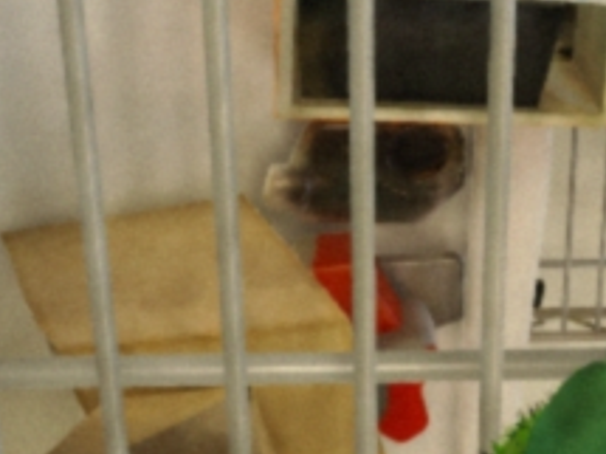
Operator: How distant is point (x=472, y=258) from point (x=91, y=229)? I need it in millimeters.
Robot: Just about 501 millimeters.
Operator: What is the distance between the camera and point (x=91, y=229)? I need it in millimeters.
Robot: 241 millimeters from the camera.
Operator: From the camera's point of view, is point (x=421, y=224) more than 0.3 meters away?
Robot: yes
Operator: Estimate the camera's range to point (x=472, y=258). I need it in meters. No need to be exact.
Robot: I'd estimate 0.73 meters.
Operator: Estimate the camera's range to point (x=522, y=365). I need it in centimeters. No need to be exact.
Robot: About 26 centimeters from the camera.
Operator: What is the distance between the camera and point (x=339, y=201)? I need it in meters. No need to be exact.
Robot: It's 0.71 meters away.
